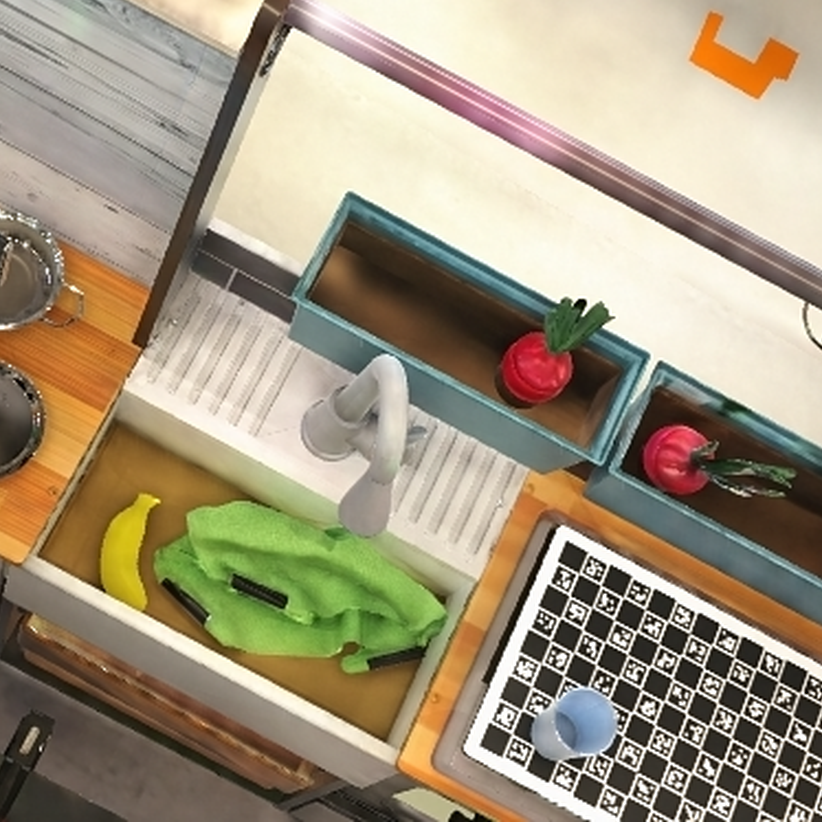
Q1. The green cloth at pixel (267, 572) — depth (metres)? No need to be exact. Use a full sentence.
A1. The green cloth at pixel (267, 572) sits 1.5 m from the camera.

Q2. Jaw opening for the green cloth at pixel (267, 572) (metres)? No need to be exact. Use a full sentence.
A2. From the image, the width of the green cloth at pixel (267, 572) is estimated at 0.1 m.

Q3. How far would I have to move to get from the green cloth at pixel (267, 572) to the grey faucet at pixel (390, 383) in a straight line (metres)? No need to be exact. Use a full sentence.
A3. Taking depth into account, the green cloth at pixel (267, 572) and the grey faucet at pixel (390, 383) are 0.3 m apart.

